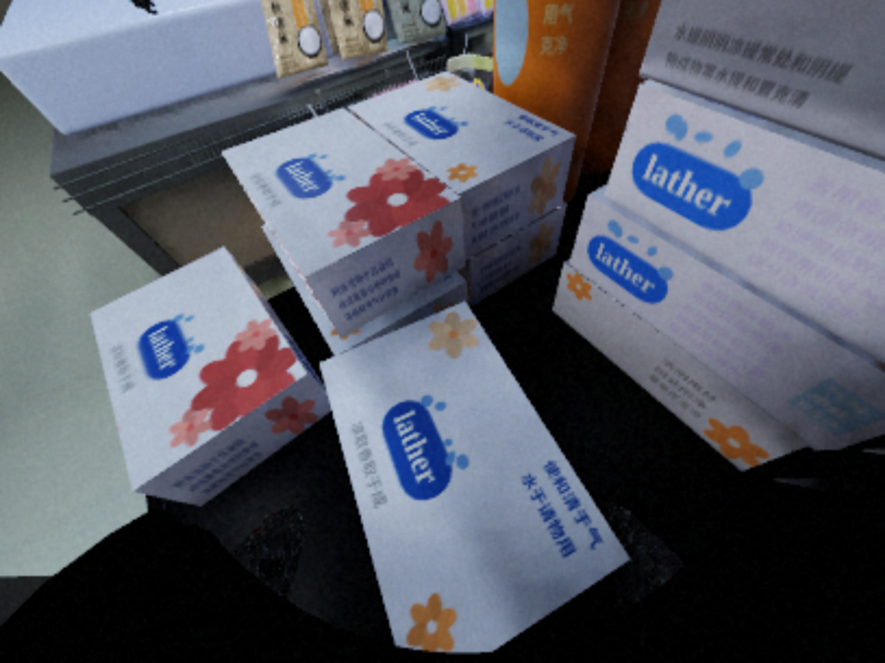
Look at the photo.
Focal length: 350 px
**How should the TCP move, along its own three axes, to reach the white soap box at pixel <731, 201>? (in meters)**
0.071 m right; 0.089 m up; 0.022 m forward

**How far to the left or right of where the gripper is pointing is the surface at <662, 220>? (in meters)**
0.064 m right

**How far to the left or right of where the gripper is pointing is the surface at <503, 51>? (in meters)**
0.023 m right

